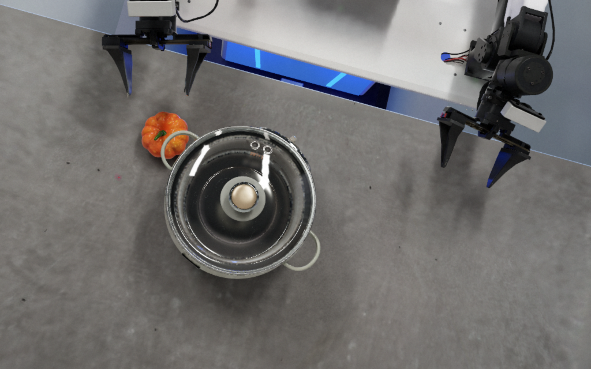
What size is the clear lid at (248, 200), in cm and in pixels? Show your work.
Actual size ≈ 23.5 cm
Edges: (165, 200), (316, 200)
Apparent size = 316 - 165 = 151 px
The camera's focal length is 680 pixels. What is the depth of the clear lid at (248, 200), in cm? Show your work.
Depth = focal length · actual size / apparent size = 680 · 23.5 / 151 = 105.8 cm
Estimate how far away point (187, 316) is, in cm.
116.4
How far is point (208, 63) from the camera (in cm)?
122.8
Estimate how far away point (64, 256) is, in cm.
114.8
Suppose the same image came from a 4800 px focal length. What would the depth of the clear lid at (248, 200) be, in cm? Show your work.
Depth = focal length · actual size / apparent size = 4800 · 23.5 / 151 = 747.0 cm
